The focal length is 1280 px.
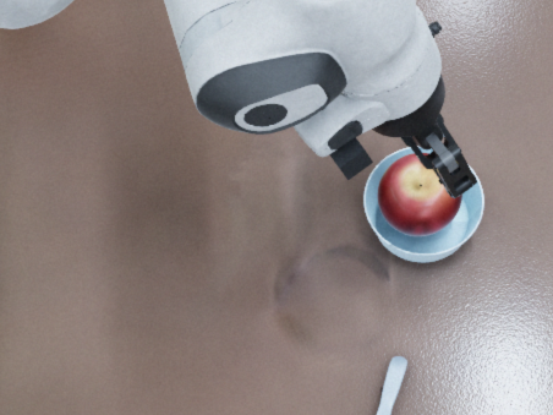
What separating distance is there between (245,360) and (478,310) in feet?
0.77

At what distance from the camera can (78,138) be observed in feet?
4.42

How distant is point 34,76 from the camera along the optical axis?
138.4 cm

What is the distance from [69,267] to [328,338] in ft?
0.88

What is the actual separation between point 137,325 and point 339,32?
0.47 meters

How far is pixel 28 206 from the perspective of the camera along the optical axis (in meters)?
1.32

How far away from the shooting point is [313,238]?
128.5cm

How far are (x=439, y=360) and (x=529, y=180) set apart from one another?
0.712ft

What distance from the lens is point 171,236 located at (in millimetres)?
1294

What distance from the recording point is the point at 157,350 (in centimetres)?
124.3

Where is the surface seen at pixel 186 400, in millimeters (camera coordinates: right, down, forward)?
(-86, 184, 1219)

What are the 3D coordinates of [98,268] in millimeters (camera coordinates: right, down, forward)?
(-176, 61, 1284)

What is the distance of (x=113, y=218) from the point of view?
1.31 metres

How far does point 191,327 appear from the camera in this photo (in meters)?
1.25

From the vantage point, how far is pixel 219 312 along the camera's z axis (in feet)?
4.12

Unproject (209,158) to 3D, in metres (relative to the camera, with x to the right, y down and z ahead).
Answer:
(-0.068, -0.050, 1.331)
